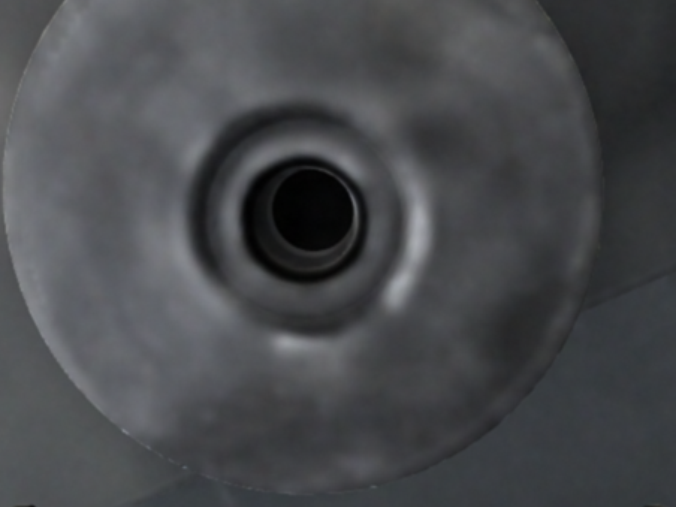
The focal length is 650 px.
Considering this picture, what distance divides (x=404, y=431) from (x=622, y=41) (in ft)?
0.31

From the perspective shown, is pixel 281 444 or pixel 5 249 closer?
pixel 281 444

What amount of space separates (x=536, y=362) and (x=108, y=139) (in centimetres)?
7.9

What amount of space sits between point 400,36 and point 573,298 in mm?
50

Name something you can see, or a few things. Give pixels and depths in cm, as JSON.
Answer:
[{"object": "grey wheel", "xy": [124, 275], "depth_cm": 10.8}]

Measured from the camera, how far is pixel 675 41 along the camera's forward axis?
14.1cm

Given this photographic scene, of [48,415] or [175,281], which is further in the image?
[48,415]

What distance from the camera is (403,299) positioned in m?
0.11

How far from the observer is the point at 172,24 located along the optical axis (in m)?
0.10

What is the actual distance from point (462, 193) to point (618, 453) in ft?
2.43

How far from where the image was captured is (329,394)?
111mm

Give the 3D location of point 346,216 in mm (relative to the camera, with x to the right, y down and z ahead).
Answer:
(2, -8, 147)

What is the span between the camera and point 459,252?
0.351ft

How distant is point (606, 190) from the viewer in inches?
5.73

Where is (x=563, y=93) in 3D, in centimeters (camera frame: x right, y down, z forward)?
(3.5, -2.5, 10.4)

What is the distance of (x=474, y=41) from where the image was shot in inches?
4.05

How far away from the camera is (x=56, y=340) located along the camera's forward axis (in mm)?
110
